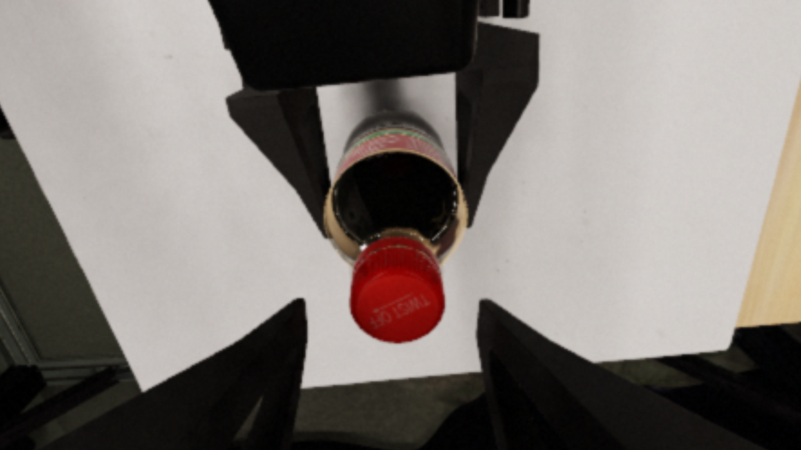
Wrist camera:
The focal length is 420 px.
1. Not the length, the width: how wide is the red bottle cap at <386, 277>? [mm]
28
